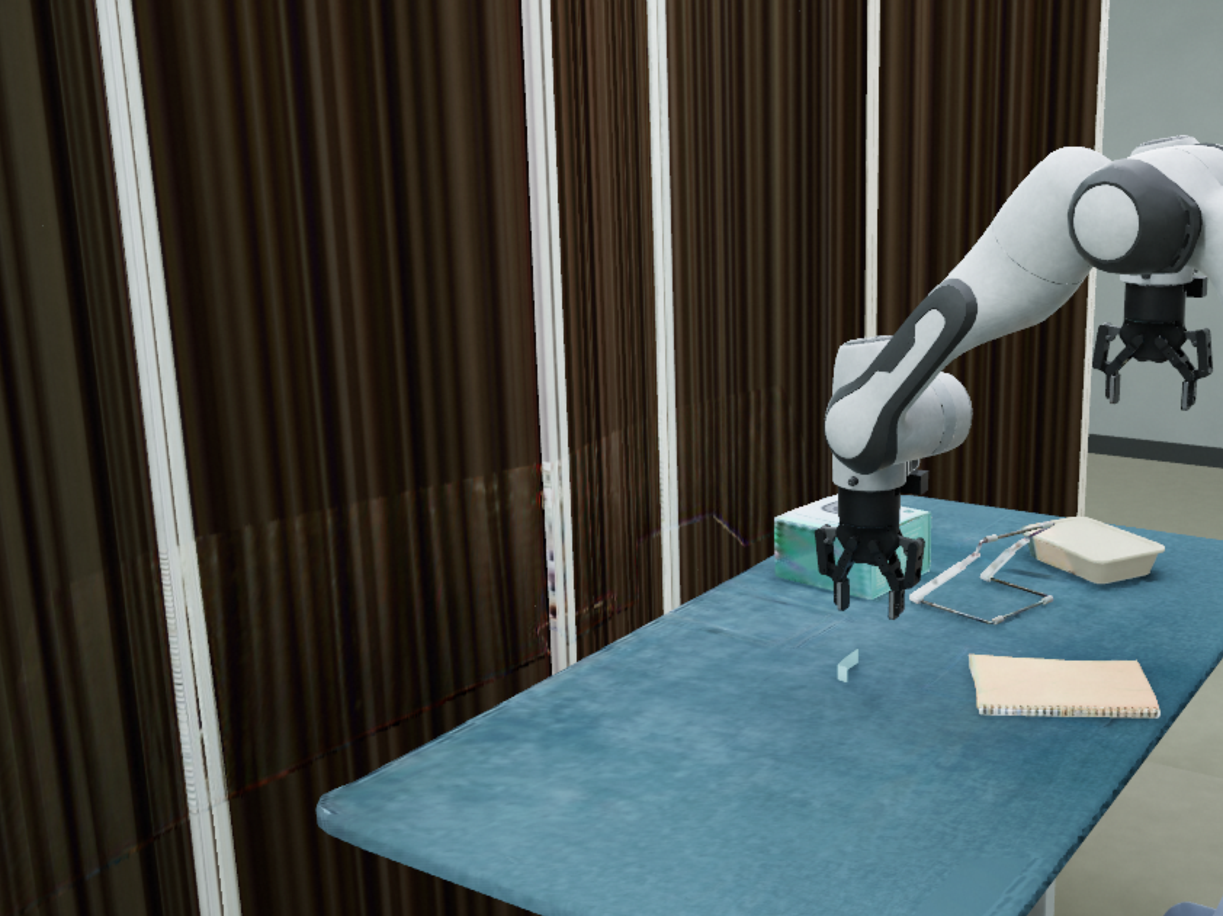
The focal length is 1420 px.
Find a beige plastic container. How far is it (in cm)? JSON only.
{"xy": [1039, 549], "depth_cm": 221.8}
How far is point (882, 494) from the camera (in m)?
1.689
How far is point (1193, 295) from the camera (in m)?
1.837
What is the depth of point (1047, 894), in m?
2.463
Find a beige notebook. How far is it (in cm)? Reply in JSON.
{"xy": [1106, 694], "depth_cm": 171.8}
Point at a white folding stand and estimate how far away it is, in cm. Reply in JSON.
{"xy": [944, 577], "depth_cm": 201.3}
